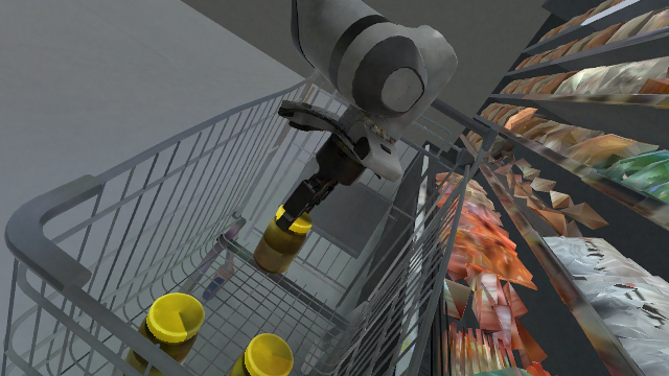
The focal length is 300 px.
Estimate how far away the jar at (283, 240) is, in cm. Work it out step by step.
Real span ≈ 6.5 cm
Opposite edges: (265, 230), (299, 249)
Span in the image = √((299 − 265)² + (249 − 230)²) = 39 px
Depth = focal length × real span ÷ span in the image = 300 × 6.5 ÷ 39 = 50.0 cm
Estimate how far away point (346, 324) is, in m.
0.687
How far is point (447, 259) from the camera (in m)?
0.389
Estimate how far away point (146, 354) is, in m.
0.188
